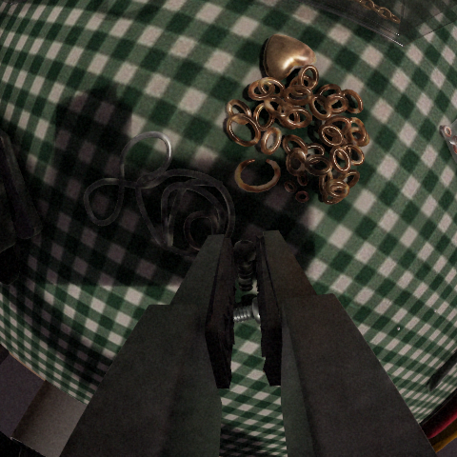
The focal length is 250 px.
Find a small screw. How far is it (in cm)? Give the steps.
Location: (246, 283)
Edges: (244, 239), (244, 291)
Span in pixels = 291 - 239 = 52 px
True span ~ 1.6 cm
Depth = focal length * true span / span in pixels = 250 * 1.6 / 52 = 7.7 cm
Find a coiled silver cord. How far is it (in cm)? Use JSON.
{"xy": [167, 234], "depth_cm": 8.8}
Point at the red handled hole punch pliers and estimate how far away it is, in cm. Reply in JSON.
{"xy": [438, 421], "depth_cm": 14.5}
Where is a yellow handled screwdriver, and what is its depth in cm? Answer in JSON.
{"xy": [439, 437], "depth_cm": 16.7}
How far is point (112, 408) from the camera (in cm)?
1.6
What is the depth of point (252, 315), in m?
0.095
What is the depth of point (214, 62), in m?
0.072
